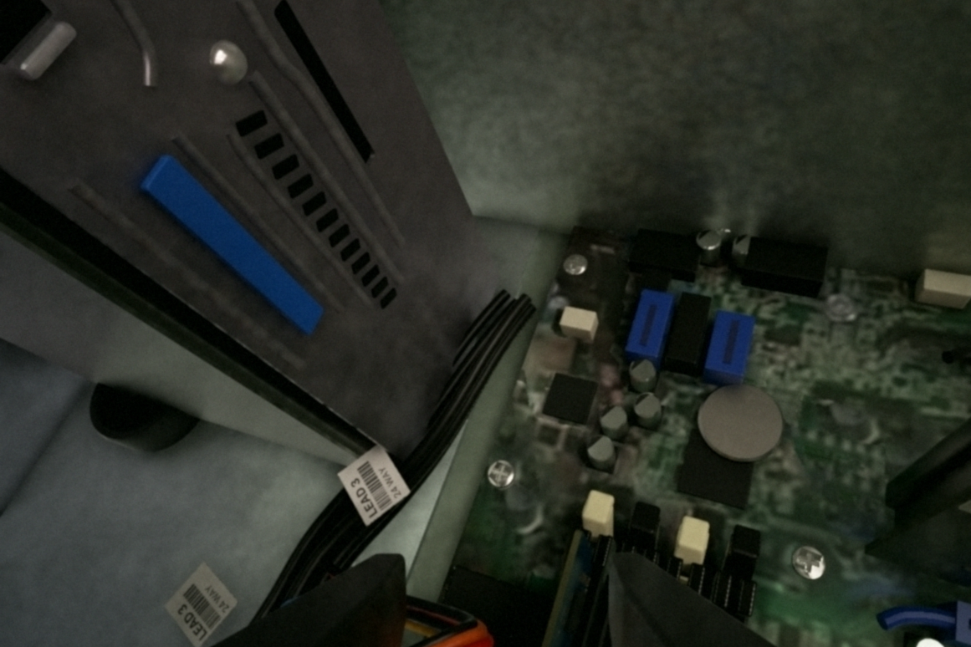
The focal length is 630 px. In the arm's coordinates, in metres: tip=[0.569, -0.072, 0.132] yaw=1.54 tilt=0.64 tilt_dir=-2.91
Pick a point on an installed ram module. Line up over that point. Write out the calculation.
Installed ram module: pixel (581, 547)
Where the gripper would land: (560, 612)
Offset right in the picture ~ 0.007 m
Offset up in the picture ~ 0.010 m
Picture right, in the arm's axes = (cos(yaw), sin(yaw)) = (cos(1.54), sin(1.54)) = (0.031, 1.000)
Picture up, in the arm's axes = (-sin(yaw), cos(yaw)) = (-1.000, 0.031)
Move = offset right * picture right + offset up * picture up = 0.007 * (0.031, 1.000) + 0.010 * (-1.000, 0.031) = (-0.010, 0.007) m
Goal = tip + move = (0.569, -0.072) + (-0.010, 0.007) = (0.559, -0.065) m
Length of the move = sqrt((-0.010)**2 + 0.007**2) = 0.012 m
Lined up before moving (within 0.02 m)? 0.012 < 0.02, so yes
